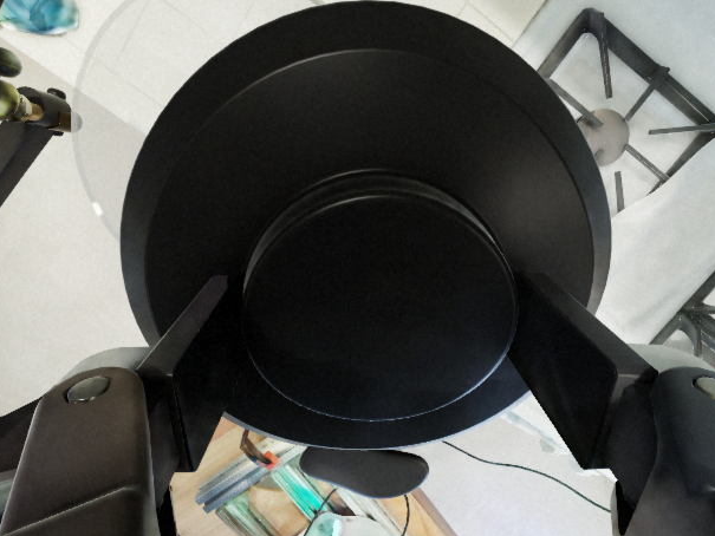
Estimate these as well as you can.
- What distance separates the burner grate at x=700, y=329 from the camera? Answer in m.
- Approx. 0.570 meters.
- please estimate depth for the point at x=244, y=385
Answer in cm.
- Approx. 11.1 centimeters.
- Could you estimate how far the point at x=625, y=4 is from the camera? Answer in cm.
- Approx. 50.6 centimeters.
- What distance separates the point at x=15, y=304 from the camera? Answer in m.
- Approx. 1.484 meters.
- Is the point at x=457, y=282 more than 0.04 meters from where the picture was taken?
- Yes.
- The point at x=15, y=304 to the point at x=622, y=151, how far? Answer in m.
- Approx. 1.995 meters.
